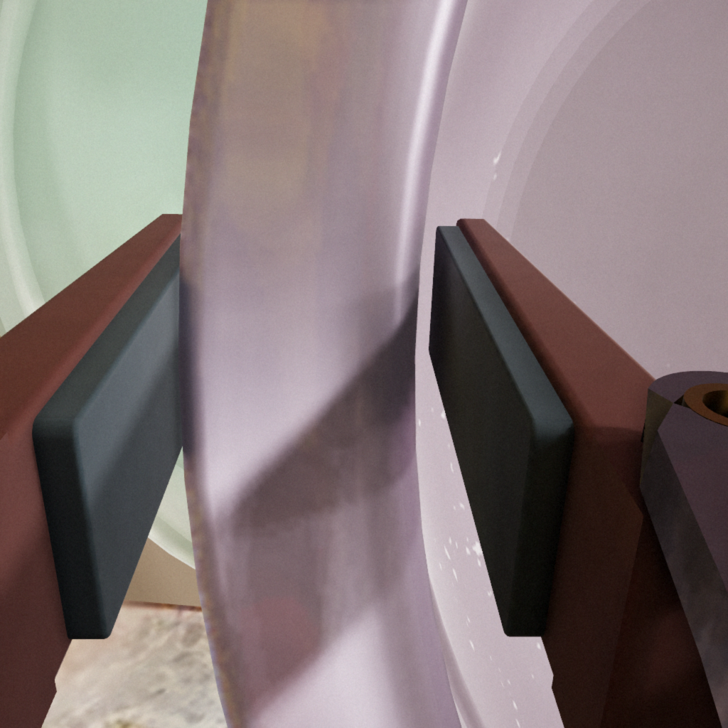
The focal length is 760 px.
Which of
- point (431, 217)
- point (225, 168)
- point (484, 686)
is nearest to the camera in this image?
point (225, 168)

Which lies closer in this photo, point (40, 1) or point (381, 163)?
point (381, 163)

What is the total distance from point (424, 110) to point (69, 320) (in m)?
0.044

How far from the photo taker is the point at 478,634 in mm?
188

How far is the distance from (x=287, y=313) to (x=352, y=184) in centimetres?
1.6

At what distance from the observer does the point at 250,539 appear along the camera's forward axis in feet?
0.282

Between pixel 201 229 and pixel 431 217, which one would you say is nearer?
pixel 201 229

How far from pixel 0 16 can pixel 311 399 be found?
143 mm

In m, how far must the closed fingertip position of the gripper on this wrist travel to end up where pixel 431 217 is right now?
0.100

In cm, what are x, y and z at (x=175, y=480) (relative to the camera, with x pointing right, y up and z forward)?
(-6.7, -4.1, 26.7)

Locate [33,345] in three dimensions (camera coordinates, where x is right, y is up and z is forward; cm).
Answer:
(-2.7, 0.1, 6.1)

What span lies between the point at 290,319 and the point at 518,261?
1.06 inches

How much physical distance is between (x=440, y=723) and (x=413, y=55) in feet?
0.261

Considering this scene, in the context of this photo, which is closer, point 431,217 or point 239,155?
point 239,155

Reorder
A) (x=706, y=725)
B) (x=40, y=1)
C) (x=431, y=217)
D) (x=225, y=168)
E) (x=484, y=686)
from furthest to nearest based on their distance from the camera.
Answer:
(x=40, y=1) > (x=431, y=217) > (x=484, y=686) > (x=225, y=168) > (x=706, y=725)

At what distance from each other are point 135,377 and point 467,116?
0.527 ft

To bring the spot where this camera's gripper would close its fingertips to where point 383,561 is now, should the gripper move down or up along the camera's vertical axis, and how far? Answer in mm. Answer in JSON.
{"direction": "down", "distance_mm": 34}

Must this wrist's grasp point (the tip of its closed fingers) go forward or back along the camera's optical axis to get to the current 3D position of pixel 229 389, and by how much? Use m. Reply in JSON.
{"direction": "back", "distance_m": 0.026}

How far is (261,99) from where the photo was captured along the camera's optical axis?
7.9cm

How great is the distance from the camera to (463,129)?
20.4cm

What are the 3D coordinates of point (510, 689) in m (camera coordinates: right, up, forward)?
(0.036, -0.081, 0.187)

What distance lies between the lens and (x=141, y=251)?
8.7 cm

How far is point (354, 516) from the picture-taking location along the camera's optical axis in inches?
3.43

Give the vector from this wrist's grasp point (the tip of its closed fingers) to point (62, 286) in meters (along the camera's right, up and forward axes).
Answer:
(-0.094, 0.015, 0.141)

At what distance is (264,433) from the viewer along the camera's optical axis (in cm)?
8.4

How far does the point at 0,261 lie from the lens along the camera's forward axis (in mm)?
182

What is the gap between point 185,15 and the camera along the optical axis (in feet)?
0.815
